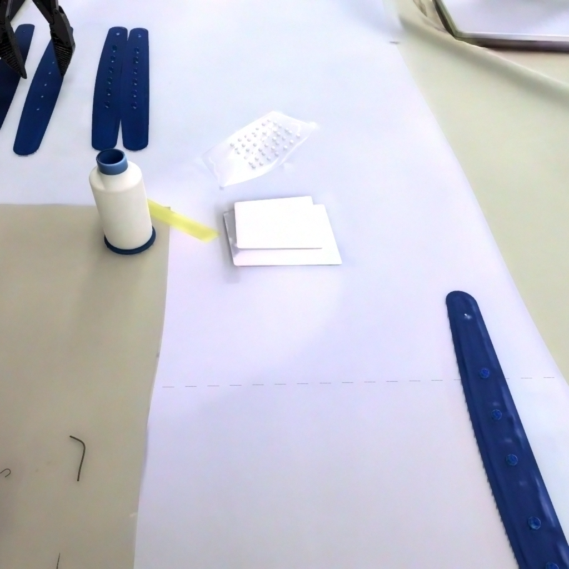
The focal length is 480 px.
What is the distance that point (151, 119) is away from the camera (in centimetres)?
72.3

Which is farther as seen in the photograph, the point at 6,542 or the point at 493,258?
the point at 493,258

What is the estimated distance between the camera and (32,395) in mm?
428

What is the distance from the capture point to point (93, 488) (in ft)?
1.255

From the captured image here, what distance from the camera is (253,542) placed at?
36.7cm

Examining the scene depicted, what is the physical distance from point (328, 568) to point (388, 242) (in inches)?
14.32

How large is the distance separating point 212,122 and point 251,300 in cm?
34.8

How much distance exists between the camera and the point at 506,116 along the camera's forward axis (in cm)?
81.0

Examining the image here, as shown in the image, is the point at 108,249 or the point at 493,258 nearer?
the point at 108,249

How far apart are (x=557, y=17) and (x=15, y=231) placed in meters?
1.138

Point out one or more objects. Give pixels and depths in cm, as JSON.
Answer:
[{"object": "blue strap", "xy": [40, 106], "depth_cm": 71.8}, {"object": "white thread spool", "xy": [121, 179], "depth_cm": 47.8}]

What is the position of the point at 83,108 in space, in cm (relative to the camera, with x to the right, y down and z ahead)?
(-30.5, -26.7, 72.9)

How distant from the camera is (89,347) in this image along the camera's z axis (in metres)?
0.465

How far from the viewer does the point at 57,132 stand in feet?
2.246

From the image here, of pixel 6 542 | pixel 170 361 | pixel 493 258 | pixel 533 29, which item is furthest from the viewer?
pixel 533 29

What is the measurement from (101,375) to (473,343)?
37.1cm

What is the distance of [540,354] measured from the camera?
19.70 inches

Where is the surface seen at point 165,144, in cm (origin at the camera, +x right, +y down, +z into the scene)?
(-17.0, -19.9, 68.5)
